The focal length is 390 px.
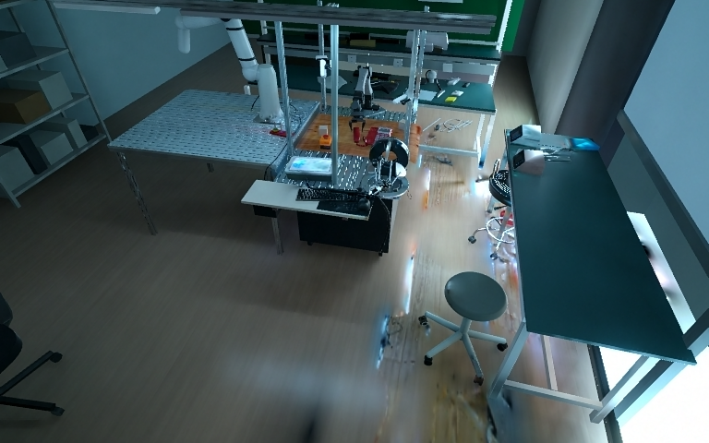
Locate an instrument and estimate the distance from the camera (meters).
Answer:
(524, 161), 2.481 meters

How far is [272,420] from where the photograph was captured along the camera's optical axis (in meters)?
2.029

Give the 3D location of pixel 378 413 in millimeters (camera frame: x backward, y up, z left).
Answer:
(-2060, -1025, -125)

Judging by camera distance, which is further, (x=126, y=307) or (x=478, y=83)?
(x=478, y=83)

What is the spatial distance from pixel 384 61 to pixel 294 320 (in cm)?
267.0

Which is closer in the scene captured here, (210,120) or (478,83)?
(210,120)

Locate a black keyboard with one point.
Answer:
(337, 197)

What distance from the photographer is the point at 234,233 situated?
315.8 cm

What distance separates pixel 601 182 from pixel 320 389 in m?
2.129

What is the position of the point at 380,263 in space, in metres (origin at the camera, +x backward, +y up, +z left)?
(-2.916, -0.317, -0.198)

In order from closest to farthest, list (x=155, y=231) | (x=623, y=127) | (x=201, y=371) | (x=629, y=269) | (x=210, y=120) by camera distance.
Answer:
(x=629, y=269)
(x=201, y=371)
(x=623, y=127)
(x=210, y=120)
(x=155, y=231)

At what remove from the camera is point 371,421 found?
79.93 inches

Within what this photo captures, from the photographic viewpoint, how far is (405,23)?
1.653 m

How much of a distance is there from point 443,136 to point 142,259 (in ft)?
10.960

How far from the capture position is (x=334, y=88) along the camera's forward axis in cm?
200.4

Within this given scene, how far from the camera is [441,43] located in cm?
354.8

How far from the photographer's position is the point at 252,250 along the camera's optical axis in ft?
9.877

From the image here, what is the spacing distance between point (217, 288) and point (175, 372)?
63.2 cm

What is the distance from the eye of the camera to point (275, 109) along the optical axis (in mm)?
2869
